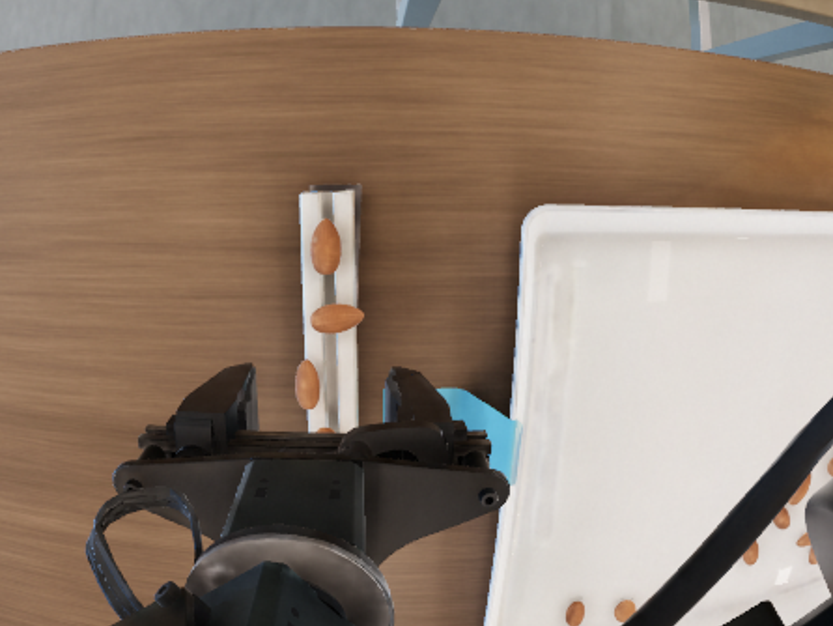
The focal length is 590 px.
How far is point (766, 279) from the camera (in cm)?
23.7
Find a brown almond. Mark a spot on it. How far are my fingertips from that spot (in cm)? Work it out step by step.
Where the fingertips would meet: at (322, 397), depth: about 19.8 cm
Brown almond: at (320, 241), depth: about 21.1 cm
Ahead = object depth - fingertip depth = 21.1 - 19.8 = 1.3 cm
Right of the fingertips: about -0.1 cm
Down from the fingertips: about -5.3 cm
Total distance = sqrt(ahead^2 + right^2 + down^2) = sqrt(1.3^2 + (-0.1)^2 + (-5.3)^2) = 5.5 cm
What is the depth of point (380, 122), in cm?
23.4
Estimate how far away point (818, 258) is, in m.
0.235
